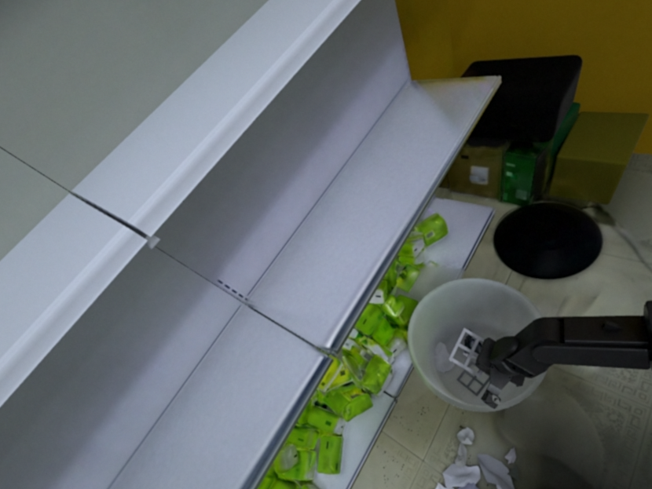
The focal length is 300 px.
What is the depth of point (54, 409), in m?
0.522
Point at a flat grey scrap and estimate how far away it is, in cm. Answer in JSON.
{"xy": [494, 474], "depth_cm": 95.3}
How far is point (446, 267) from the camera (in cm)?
125.0
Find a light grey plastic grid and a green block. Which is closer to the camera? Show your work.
Light grey plastic grid: pixel (471, 352), depth ≈ 76.3 cm
Green block: pixel (375, 370), depth ≈ 102.2 cm
Comparison: 76.3 < 102.2
Closer to the camera: light grey plastic grid
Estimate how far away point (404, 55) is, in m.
0.944
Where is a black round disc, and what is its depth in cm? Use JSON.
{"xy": [543, 240], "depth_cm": 119.1}
